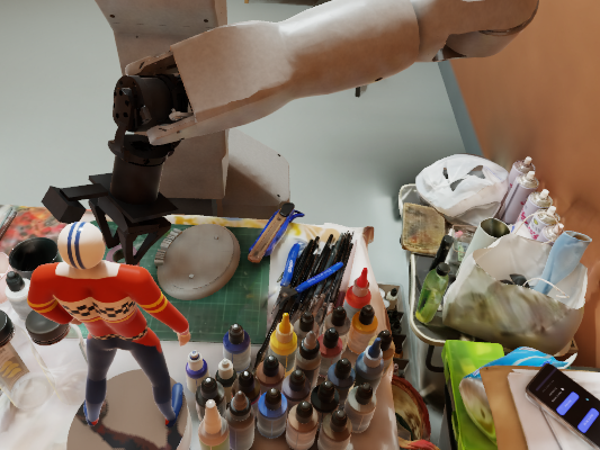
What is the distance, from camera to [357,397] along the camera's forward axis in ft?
1.898

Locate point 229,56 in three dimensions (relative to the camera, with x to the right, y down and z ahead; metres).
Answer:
(-0.077, -0.182, 0.551)

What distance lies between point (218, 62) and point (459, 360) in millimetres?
871

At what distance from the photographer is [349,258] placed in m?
0.809

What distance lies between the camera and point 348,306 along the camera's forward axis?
0.683 m

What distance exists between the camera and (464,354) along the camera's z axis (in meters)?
1.141

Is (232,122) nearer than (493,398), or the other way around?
(232,122)

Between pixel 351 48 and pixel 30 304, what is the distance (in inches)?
16.18

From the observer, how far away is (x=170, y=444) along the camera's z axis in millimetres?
555

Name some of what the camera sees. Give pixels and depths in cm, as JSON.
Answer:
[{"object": "stained brown block", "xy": [426, 222], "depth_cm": 151.5}, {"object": "white bag", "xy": [524, 288], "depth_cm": 110.7}]

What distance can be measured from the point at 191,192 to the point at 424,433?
2.598 feet

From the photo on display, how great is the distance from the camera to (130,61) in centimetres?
91.1

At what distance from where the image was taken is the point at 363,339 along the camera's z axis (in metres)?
0.666

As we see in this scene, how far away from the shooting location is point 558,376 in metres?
0.833

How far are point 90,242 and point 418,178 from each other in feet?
4.491

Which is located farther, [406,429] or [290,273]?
[406,429]

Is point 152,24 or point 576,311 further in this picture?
point 576,311

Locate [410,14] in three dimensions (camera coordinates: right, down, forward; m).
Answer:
(0.125, -0.240, 0.579)
